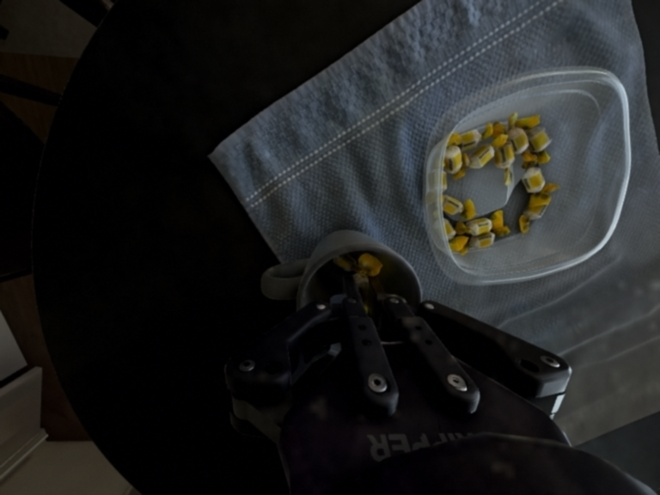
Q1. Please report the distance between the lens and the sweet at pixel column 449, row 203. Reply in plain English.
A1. The depth is 22.8cm.

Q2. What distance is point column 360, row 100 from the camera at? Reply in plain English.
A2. Around 21.0cm.

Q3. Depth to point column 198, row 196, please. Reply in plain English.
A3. 23.2cm.

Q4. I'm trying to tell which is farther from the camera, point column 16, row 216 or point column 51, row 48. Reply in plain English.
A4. Point column 51, row 48 is further.

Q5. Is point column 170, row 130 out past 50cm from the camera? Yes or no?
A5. no

